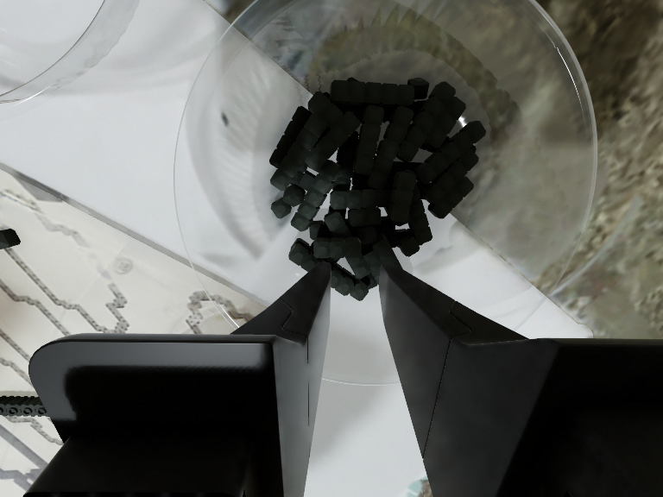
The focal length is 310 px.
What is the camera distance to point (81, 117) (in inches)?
5.63

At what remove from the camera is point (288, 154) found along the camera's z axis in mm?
140

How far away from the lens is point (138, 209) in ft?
0.512

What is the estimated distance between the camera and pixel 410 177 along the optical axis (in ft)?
0.461

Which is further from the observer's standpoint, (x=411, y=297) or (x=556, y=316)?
(x=556, y=316)

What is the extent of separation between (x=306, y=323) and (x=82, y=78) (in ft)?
0.530

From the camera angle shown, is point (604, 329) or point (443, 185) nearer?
point (443, 185)

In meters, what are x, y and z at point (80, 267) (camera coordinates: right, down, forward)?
(-0.130, 0.010, 0.159)

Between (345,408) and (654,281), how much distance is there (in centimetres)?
21.6

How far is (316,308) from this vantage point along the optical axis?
0.228 ft

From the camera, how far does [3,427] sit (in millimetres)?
180

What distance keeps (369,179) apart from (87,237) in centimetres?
14.5

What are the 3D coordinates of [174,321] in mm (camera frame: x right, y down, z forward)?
(-88, 41, 171)

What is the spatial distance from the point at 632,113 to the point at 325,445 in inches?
10.67

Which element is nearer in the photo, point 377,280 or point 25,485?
point 377,280

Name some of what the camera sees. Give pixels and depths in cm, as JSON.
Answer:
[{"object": "long black block", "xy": [369, 142], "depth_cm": 14.1}]

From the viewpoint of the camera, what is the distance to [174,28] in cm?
13.7

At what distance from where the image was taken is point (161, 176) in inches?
6.02
